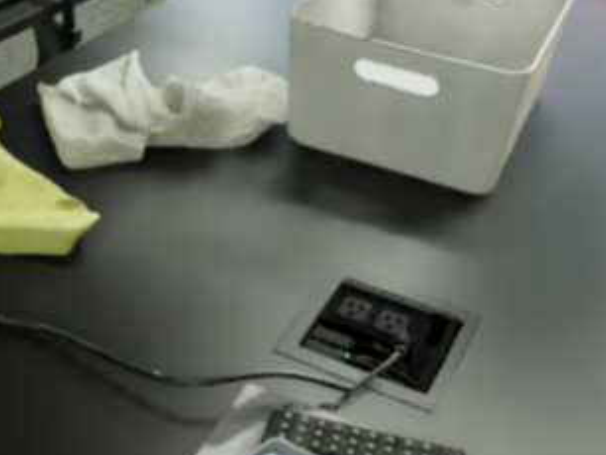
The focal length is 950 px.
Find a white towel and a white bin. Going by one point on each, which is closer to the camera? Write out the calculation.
White towel: at (90, 133), depth ≈ 112.5 cm
White bin: at (404, 84), depth ≈ 136.4 cm
Comparison: 112.5 < 136.4
Closer to the camera: white towel
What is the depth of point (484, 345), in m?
0.930
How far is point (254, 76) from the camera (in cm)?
128.3
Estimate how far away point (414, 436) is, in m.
0.822
